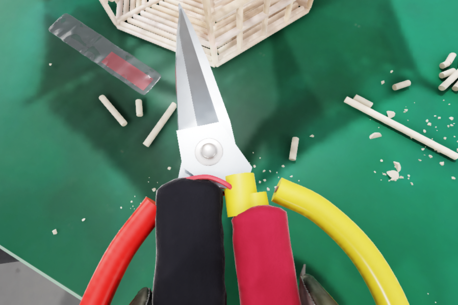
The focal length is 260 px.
Input: Along the tool's up/down axis, how far is the short white stick at 153,134 from the gripper's pointing line (millimetres)?
Output: up: 21
Input: Along the tool's up/down axis, how far is the broken chopstick at 111,109 from the gripper's pointing line (millimetres)?
Output: up: 34
Input: Along the tool's up/down axis, how far is point 304,144 from the gripper's pointing line (millimetres)?
Output: up: 15
Input: Along the tool's up/down axis, how far is point 39,11 from the gripper's pointing line (millimetres)?
Output: up: 101
Input: In the left-right direction, how far is the short white stick at 153,134 from the fingers (millimetres)?
Output: left: 50
Input: Going 60 millimetres along the direction the fingers point: short of the broken chopstick at 111,109 still?
Output: Yes.
Input: How far left or right should I steer the arm to line up with point 304,144 (millimetres)?
Output: right: 55
